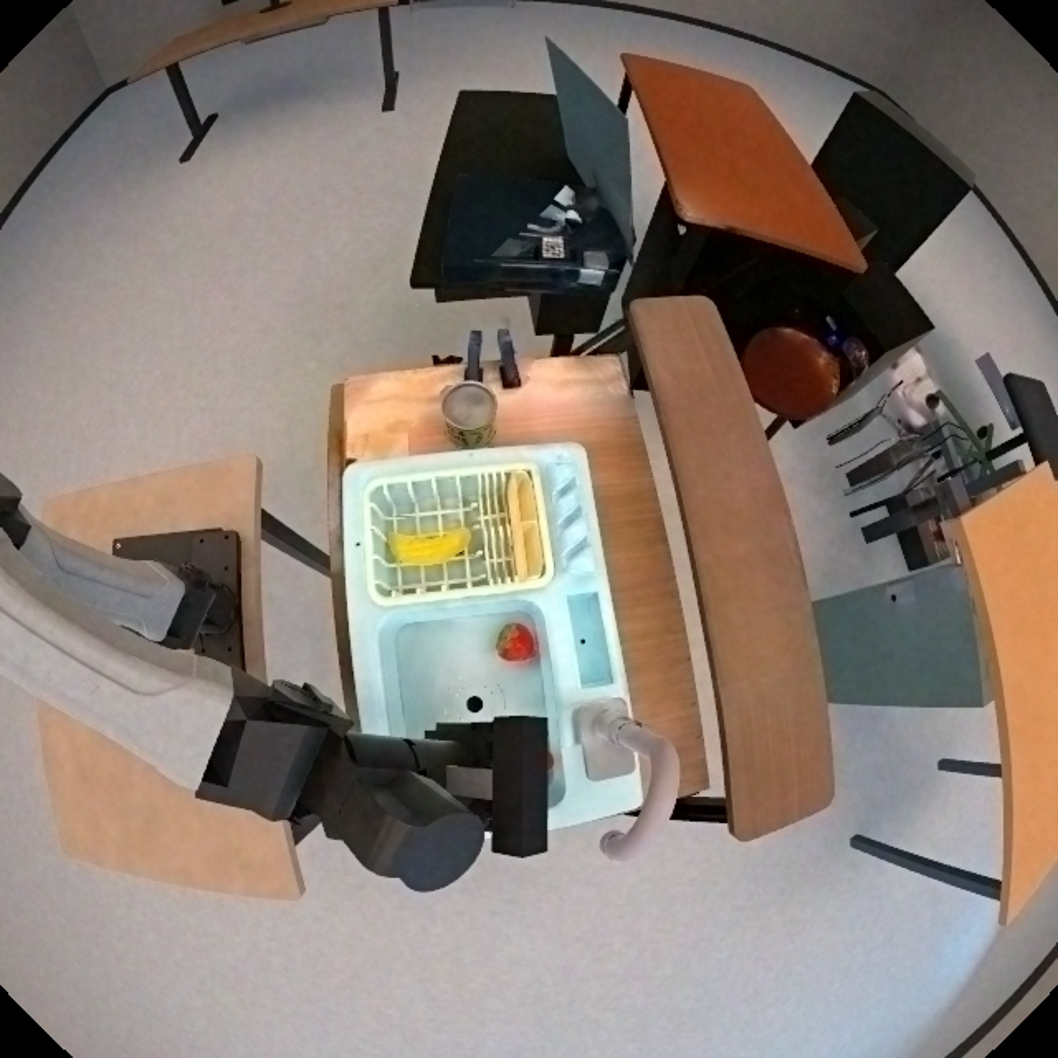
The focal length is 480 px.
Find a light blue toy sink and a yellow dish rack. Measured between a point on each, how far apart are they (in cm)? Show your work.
Light blue toy sink: pixel (412, 658), depth ≈ 48.8 cm
Yellow dish rack: pixel (519, 485), depth ≈ 51.0 cm
Gap in the image plane ≈ 21.7 cm
Depth gap = 51.0 - 48.8 = 2.2 cm
Straight-line distance = sqrt(gap in the image plane^2 + depth gap^2) = sqrt(21.7^2 + 2.2^2) = 21.8 cm
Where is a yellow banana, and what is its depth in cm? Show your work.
Position in the image: (422, 554)
Edges: (391, 550), (467, 544)
Size in pixels = sqrt((467 - 391)^2 + (550 - 544)^2) = 76 px
True size ≈ 7.9 cm
Depth = focal length * true size / size in pixels = 480 * 7.9 / 76 = 49.9 cm
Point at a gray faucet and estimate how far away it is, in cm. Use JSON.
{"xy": [602, 752], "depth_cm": 41.7}
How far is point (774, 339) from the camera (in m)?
1.06
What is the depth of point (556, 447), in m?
0.50
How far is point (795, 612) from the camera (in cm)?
46.5
